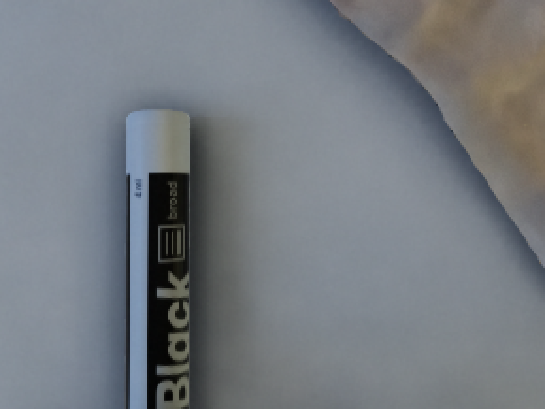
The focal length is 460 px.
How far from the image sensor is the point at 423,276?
0.497 ft

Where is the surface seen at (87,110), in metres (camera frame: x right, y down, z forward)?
(-0.059, -0.031, 0.137)

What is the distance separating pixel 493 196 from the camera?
0.154 m

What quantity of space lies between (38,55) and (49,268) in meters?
0.067

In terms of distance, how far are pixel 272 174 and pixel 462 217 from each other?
0.061 m

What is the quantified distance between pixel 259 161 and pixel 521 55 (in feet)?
0.285

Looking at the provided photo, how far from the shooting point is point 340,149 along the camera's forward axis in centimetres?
14.7

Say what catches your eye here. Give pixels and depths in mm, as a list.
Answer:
- marker [165, 311]: 125 mm

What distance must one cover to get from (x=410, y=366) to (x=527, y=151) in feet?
0.238

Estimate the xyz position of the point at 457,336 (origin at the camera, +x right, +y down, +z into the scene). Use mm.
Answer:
(54, 37, 153)

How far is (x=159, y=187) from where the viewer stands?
12.3 cm

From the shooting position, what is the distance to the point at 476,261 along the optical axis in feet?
0.503

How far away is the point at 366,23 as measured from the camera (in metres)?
0.131

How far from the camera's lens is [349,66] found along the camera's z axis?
14.7 cm

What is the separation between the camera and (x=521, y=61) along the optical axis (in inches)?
5.61
